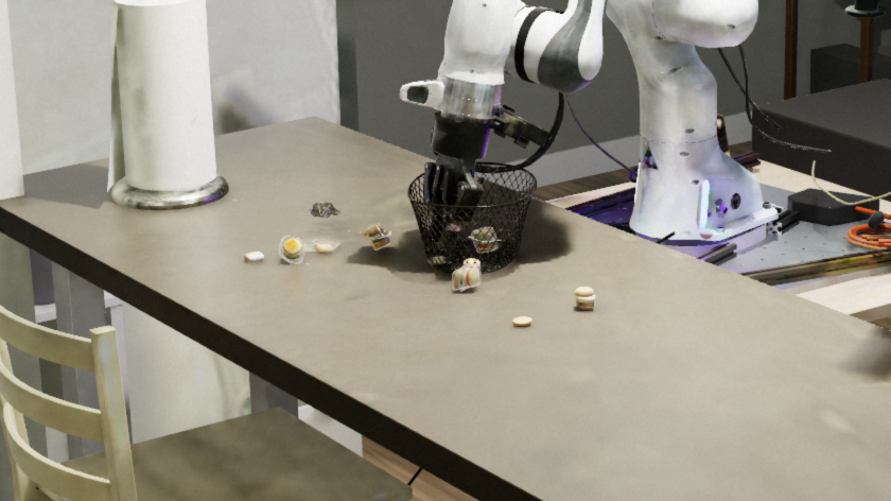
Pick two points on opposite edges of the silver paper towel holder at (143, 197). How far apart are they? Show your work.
True span ≈ 17.6 cm
Edge pixels: (111, 194), (228, 190)
Span in pixels = √((228 - 111)² + (194 - 190)²) = 117 px
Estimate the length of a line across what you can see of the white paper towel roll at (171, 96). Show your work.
True span ≈ 14.8 cm
Edge pixels: (111, 96), (210, 96)
Span in pixels = 210 - 111 = 99 px
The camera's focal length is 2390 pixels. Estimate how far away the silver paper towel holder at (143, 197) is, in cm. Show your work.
Distance = focal length · true span / span in pixels = 2390 · 17.6 / 117 = 359.5 cm
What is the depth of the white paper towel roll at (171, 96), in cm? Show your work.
Distance = focal length · true span / span in pixels = 2390 · 14.8 / 99 = 357.3 cm
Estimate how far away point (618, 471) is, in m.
2.56
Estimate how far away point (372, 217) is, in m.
3.47
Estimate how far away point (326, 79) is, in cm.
469.2
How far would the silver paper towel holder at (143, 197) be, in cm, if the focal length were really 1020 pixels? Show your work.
Distance = focal length · true span / span in pixels = 1020 · 17.6 / 117 = 153.4 cm
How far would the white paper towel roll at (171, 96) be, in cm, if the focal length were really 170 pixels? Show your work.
Distance = focal length · true span / span in pixels = 170 · 14.8 / 99 = 25.4 cm
